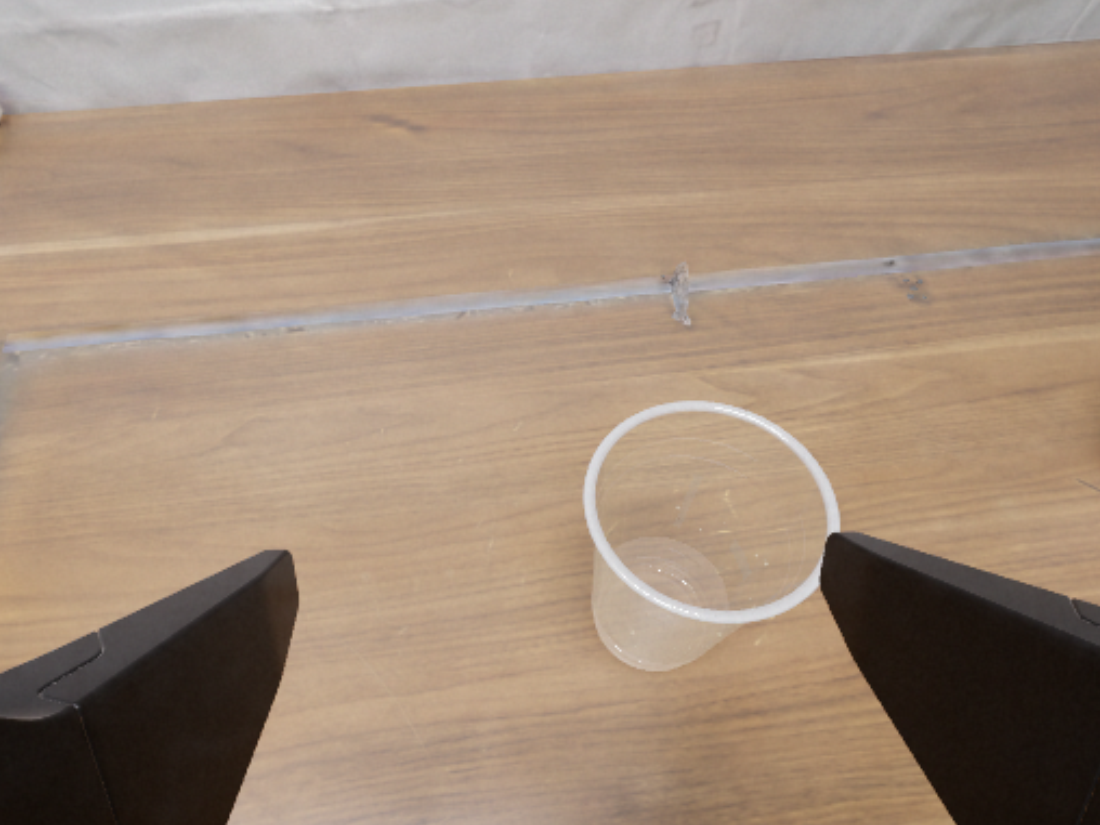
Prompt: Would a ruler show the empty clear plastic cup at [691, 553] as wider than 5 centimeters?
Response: yes

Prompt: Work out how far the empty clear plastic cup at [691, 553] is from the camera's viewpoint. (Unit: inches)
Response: 14.2 inches

